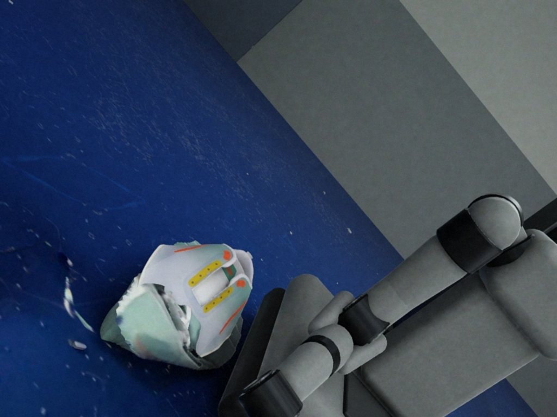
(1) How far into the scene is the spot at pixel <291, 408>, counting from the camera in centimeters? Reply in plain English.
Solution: Roughly 69.5 centimetres from the viewpoint.
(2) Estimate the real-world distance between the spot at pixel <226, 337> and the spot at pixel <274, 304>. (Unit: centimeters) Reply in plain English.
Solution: Approximately 20.8 centimetres.
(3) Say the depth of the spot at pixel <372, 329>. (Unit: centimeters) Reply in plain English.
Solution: About 91.3 centimetres.
